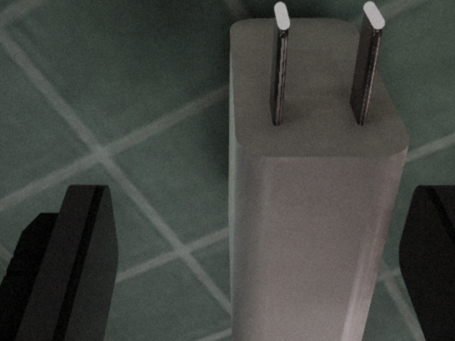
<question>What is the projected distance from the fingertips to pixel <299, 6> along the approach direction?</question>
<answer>3.5 cm</answer>
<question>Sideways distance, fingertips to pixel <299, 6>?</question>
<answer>0.9 cm to the right</answer>
